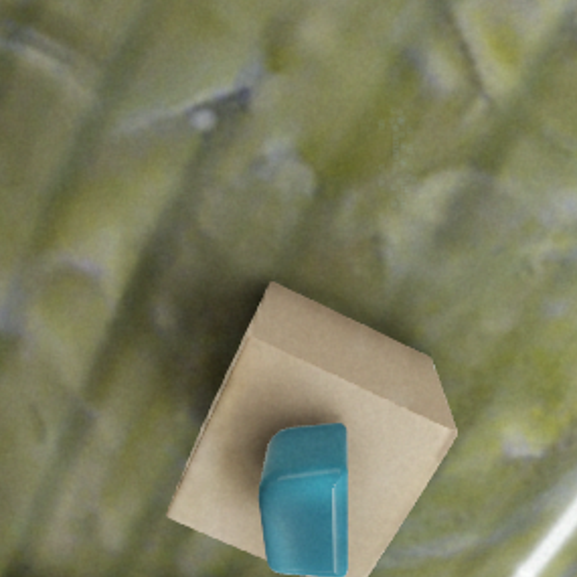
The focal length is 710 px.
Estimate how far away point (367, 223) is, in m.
0.229
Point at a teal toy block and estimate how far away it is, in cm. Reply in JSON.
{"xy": [300, 497], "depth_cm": 15.9}
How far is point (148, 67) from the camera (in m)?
0.212
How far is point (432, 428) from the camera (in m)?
0.186
